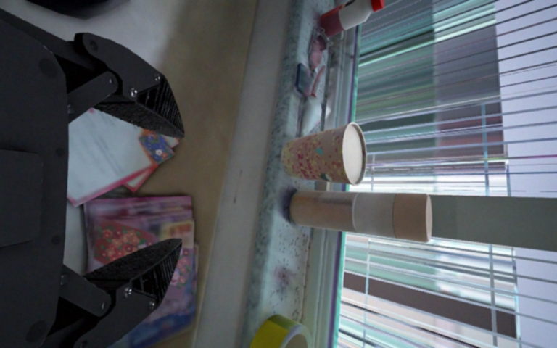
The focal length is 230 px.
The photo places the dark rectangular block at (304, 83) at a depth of 42.6 cm.
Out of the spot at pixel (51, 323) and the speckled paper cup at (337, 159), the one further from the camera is the speckled paper cup at (337, 159).
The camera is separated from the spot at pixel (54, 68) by 6.2 cm.
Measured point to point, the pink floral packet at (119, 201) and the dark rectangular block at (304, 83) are 36.4 cm apart.
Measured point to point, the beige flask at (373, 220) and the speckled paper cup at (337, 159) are 9.6 cm apart.
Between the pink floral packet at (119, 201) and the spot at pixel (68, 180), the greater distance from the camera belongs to the pink floral packet at (119, 201).
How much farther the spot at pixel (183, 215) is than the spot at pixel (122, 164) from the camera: 7.5 cm.
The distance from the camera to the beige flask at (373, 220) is 31.0 cm.
